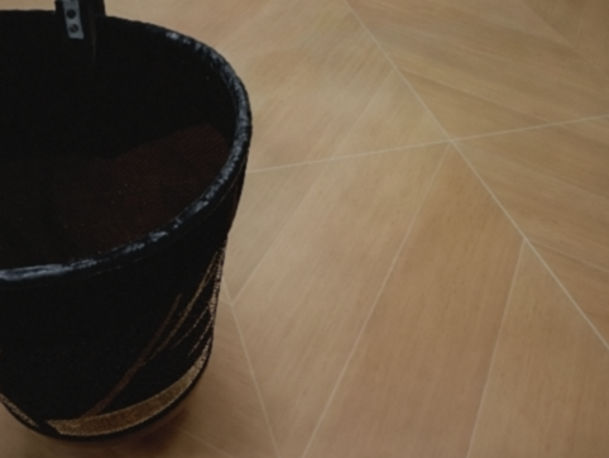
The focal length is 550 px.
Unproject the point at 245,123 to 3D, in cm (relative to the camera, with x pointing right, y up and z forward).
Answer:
(-3.3, 6.0, 31.0)

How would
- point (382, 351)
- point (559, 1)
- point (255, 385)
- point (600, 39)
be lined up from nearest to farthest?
point (255, 385) → point (382, 351) → point (600, 39) → point (559, 1)

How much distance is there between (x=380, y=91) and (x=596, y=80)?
0.43 m

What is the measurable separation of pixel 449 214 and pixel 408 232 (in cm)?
7.1

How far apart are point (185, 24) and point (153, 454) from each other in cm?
74.5

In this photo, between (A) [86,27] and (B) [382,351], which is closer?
(A) [86,27]

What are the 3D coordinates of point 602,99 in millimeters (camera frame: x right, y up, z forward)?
(529, 230, 975)

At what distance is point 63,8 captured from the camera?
357 mm

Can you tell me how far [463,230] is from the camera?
72.4cm

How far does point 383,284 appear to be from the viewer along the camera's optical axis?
0.65 metres

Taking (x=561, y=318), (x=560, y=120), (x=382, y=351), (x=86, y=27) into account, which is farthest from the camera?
(x=560, y=120)

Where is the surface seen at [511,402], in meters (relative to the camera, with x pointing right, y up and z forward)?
(0.215, -0.181, 0.571)

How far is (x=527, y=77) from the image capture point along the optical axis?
0.99 metres

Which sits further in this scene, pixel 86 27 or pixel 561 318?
pixel 561 318

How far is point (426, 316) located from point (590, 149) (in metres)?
0.46

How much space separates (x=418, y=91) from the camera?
92.3cm

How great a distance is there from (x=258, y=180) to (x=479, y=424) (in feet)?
1.32

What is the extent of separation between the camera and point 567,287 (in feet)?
2.24

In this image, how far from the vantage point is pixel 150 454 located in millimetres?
495

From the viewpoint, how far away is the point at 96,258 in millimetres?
240

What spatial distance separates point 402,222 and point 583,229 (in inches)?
10.07

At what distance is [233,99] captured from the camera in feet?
1.08

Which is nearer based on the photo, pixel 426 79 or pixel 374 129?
pixel 374 129
